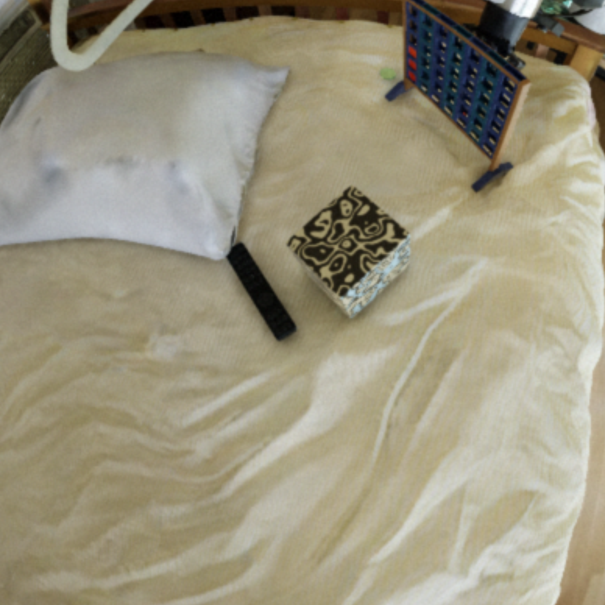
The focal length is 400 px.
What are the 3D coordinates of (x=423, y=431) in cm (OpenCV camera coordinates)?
(16.4, 17.6, 51.0)

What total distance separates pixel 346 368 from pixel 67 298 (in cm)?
53.4

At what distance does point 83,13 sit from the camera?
863 millimetres

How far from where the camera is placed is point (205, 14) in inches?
53.12

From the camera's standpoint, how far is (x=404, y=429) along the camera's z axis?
517 mm

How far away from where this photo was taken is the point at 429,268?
1.942 ft

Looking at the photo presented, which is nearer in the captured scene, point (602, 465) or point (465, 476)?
point (465, 476)

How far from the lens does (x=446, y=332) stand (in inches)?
22.25

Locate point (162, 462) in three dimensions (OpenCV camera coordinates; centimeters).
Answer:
(-21.2, 23.8, 54.2)

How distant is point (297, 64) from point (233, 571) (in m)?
0.942

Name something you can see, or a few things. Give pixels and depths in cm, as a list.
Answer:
- white clothes hanger [92, 56]: 17.4 cm
- blue gameboard [470, 58]: 47.1 cm
- patterned black box [340, 236]: 52.6 cm
- white pillow [173, 117]: 57.4 cm
- black remote [286, 326]: 58.5 cm

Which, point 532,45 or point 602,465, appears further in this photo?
point 532,45

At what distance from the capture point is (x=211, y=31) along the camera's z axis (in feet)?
2.854

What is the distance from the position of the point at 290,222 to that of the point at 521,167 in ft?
1.339

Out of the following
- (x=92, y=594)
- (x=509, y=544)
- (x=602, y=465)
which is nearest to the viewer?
(x=509, y=544)

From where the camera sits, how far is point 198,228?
0.581 meters

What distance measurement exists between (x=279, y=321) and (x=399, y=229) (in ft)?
0.715

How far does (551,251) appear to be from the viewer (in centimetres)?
53.9
